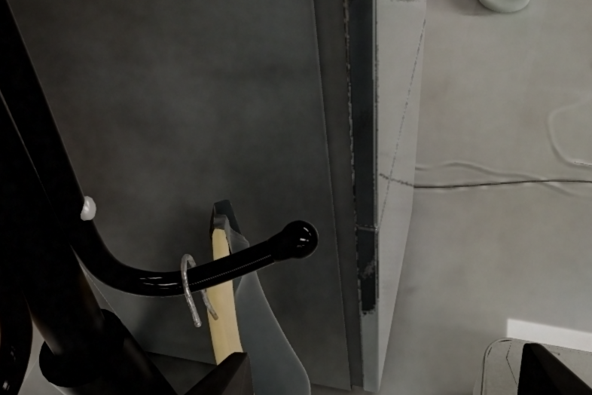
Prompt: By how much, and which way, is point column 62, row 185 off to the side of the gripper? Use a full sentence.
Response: Measured left/right from the fingertips, point column 62, row 185 sits 14.4 cm to the left.

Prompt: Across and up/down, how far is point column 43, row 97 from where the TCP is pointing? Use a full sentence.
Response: To face point column 43, row 97 head-on, the hand should translate 13.7 cm to the left and 0.6 cm up.

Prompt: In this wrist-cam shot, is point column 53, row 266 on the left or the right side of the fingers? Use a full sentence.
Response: Compared with the jaws, point column 53, row 266 is off to the left.

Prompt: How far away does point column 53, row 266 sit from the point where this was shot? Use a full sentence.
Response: The distance from the camera to point column 53, row 266 is 29.1 cm.

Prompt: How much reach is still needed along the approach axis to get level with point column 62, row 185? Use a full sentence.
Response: In the pointing direction, the distance still to close between the jaws and point column 62, row 185 is 14.6 cm.

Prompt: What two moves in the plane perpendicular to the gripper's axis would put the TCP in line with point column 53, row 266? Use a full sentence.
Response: In the gripper's own frame, pointing the fingers straight at point column 53, row 266 calls for a shift of 16.3 cm to the left and 8.6 cm down.

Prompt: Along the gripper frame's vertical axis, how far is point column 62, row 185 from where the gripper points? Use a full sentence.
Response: The up/down move of the end effector in its own frame that lines it up with point column 62, row 185 is 3.7 cm down.

